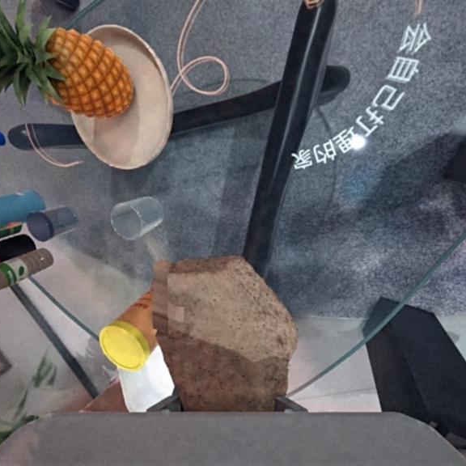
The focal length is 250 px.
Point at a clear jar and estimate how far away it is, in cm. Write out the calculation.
Position in the image: (39, 227)
Endpoints: (49, 208), (56, 236)
Size in the image = sqrt((56 - 49)**2 + (236 - 208)**2) = 29 px
True size ~ 5.7 cm
Depth = focal length * true size / size in the image = 250 * 5.7 / 29 = 49.1 cm
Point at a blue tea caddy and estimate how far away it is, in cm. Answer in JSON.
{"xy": [12, 210], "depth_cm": 49.8}
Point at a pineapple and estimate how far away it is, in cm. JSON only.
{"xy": [69, 70], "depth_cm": 30.1}
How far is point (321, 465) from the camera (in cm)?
9.9
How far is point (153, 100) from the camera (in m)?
0.393
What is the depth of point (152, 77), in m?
0.381
